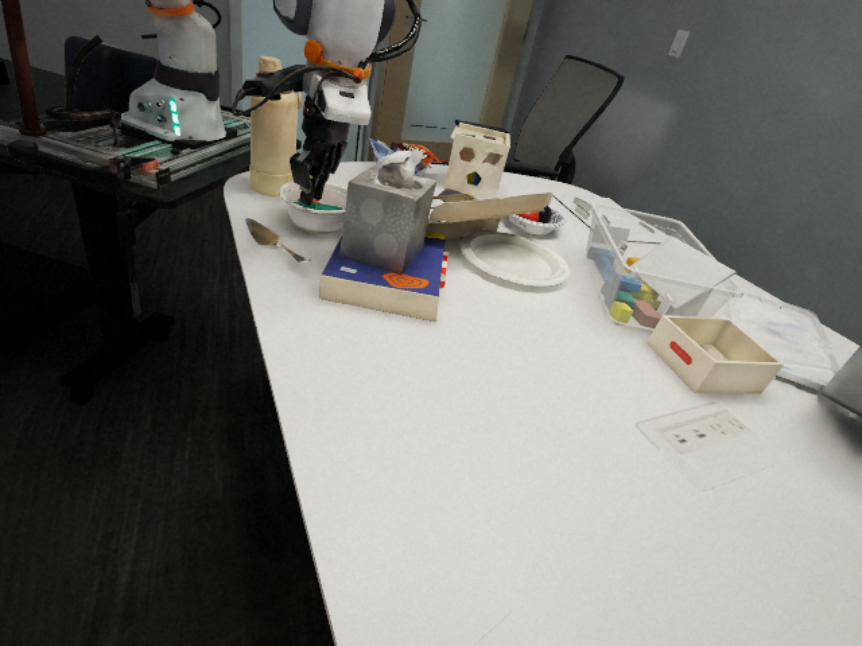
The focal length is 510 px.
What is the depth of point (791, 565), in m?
0.549
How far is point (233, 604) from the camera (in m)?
1.135
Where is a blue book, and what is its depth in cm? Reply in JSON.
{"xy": [418, 284], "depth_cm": 80.2}
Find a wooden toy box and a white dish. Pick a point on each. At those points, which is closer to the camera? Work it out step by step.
Wooden toy box: pixel (490, 160), depth ≈ 141.4 cm
White dish: pixel (551, 268), depth ≈ 105.0 cm
Depths: 105.0 < 141.4
Closer: white dish
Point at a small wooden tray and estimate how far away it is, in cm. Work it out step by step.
Position in the image: (722, 366)
Edges: (664, 314), (757, 394)
Apparent size = √((757 − 664)² + (394 − 314)²) = 123 px
True size ≈ 18.7 cm
Depth = focal length × true size ÷ apparent size = 510 × 18.7 ÷ 123 = 77.5 cm
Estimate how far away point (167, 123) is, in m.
1.108
